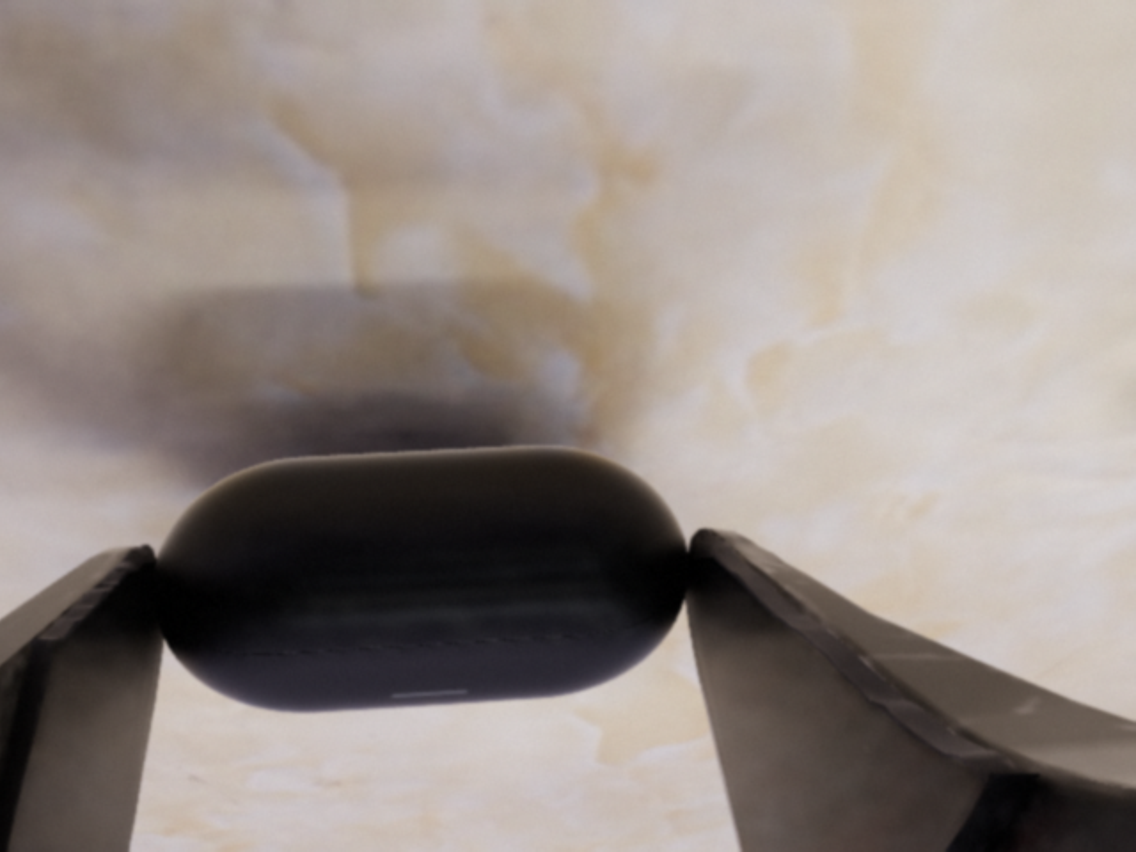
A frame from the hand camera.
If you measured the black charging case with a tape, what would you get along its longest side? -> Approx. 65 mm.
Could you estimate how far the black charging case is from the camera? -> Approx. 128 mm.
